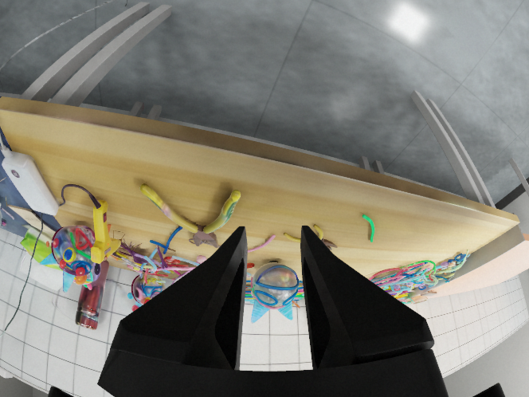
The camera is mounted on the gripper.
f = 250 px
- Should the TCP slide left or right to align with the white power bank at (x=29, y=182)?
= left
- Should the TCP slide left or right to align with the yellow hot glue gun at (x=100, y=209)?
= left
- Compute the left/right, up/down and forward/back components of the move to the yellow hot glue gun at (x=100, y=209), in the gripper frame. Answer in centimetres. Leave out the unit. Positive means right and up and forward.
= -28.2, -12.1, 18.0
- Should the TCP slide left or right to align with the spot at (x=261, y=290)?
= left
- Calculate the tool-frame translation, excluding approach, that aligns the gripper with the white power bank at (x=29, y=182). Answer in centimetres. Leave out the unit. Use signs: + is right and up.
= -39.7, -4.7
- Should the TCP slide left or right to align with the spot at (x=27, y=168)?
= left
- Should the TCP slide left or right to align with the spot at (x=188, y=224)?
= left
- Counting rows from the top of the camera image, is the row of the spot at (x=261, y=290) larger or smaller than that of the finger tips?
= larger
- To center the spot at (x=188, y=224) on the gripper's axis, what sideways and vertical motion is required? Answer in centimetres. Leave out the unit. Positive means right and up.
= -14.2, -16.9
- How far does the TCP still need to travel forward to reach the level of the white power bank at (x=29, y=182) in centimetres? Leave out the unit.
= 14.4
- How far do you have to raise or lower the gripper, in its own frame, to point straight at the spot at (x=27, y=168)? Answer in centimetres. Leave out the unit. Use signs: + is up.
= -2.0
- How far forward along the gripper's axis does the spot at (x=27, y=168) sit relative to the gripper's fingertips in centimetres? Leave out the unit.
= 13.8
